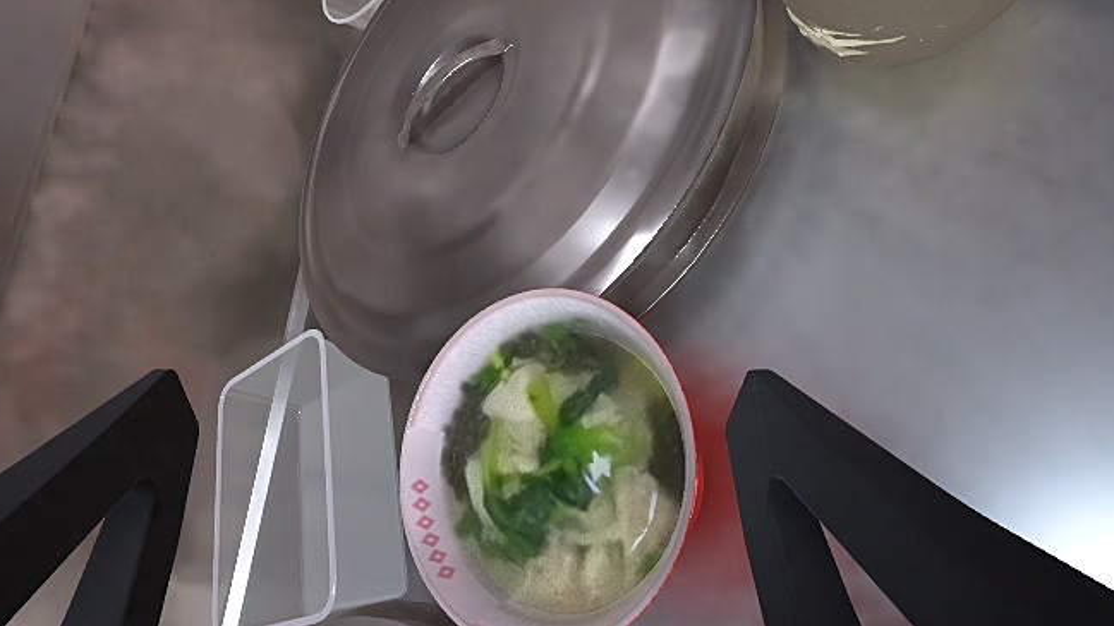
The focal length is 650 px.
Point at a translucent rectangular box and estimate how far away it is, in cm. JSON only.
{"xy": [333, 537], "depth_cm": 43.9}
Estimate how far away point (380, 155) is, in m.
0.522
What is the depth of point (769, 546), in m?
0.086
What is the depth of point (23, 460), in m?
0.069
